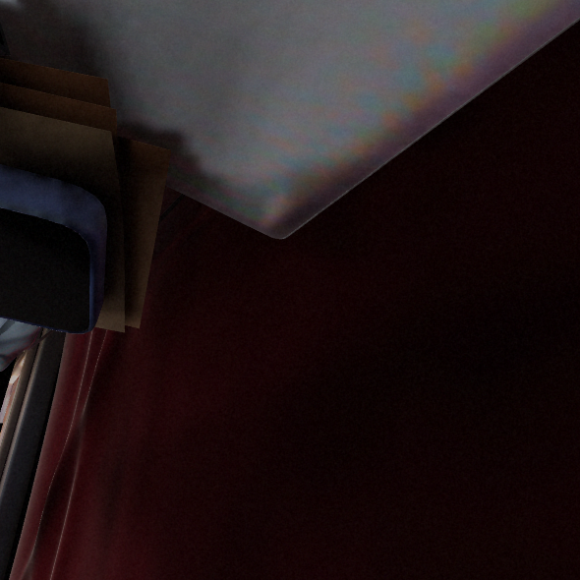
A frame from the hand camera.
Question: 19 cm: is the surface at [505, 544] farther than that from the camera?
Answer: Yes

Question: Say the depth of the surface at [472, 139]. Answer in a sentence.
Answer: From the viewpoint of this photo, the surface at [472, 139] is 49.2 cm away.

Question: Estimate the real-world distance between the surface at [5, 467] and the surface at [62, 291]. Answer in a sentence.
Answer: The distance from the surface at [5, 467] to the surface at [62, 291] is 146.1 cm.

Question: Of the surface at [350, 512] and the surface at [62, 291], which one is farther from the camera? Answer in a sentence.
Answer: Ranking the surface at [62, 291] and the surface at [350, 512] by depth, the farther comes out as the surface at [350, 512].

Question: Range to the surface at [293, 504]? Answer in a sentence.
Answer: The image puts the surface at [293, 504] at a depth of 51.7 cm.

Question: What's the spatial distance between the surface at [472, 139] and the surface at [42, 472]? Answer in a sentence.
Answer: Going straight from the surface at [472, 139] to the surface at [42, 472] covers 104.4 cm.

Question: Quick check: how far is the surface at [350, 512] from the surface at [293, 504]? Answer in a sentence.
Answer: A string stretched from the surface at [350, 512] to the surface at [293, 504] would measure 7.1 cm.

